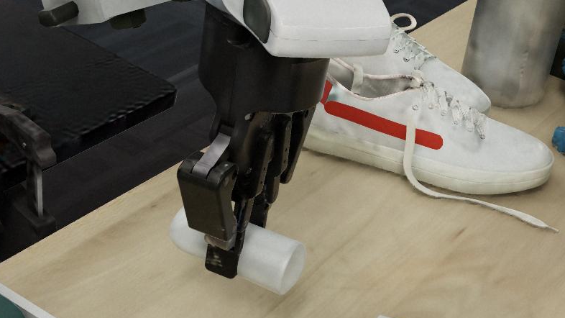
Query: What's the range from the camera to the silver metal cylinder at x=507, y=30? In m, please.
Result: 0.93
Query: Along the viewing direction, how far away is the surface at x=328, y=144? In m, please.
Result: 0.85
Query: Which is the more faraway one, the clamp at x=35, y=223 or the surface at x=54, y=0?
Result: clamp at x=35, y=223
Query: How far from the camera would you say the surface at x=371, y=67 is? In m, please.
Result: 0.93
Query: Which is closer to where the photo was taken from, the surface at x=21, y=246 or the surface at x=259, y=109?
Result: surface at x=259, y=109
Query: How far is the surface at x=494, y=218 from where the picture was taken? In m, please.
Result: 0.81
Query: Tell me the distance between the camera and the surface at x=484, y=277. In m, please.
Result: 0.74
